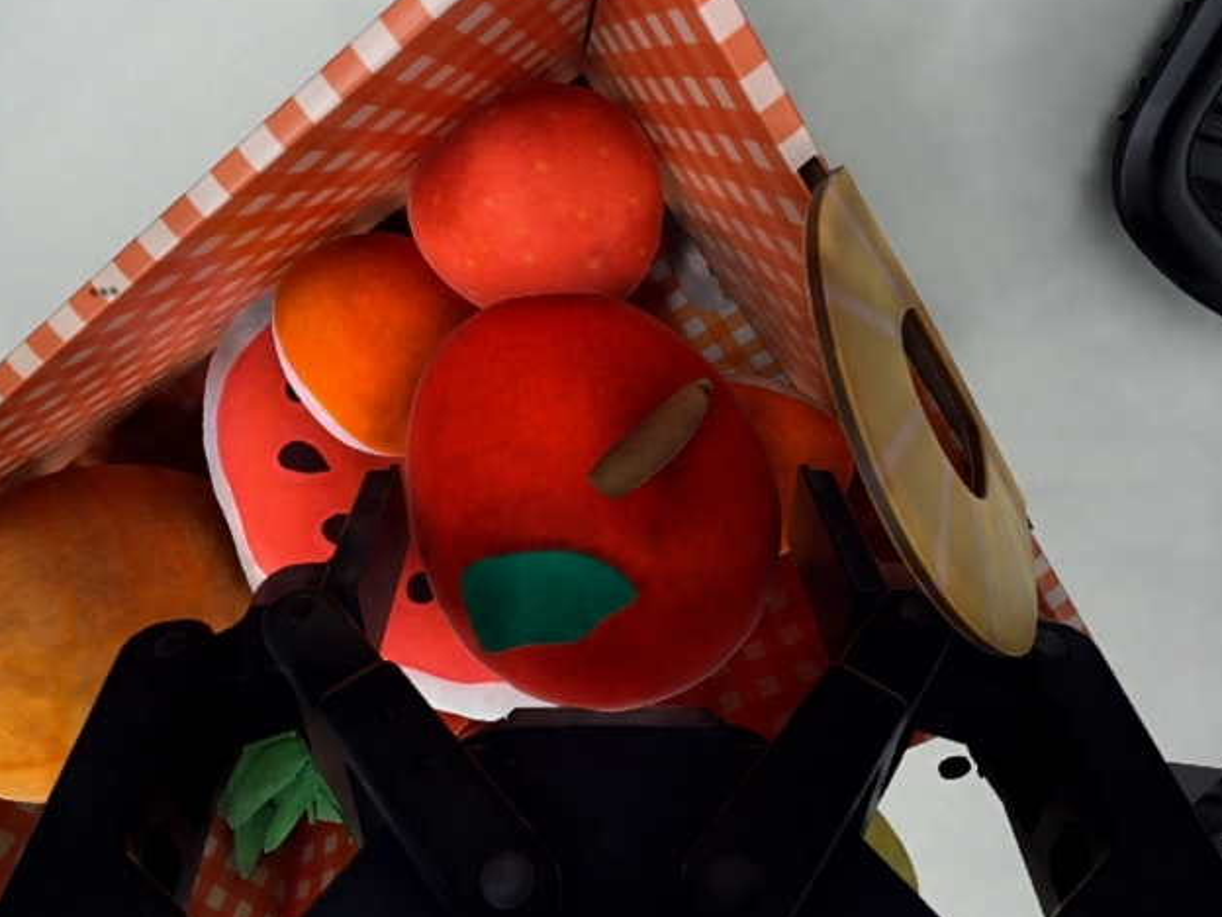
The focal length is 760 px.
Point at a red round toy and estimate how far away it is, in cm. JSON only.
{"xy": [533, 437], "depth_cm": 13.5}
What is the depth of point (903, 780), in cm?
33.8
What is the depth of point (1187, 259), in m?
0.184
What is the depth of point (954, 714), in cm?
12.4
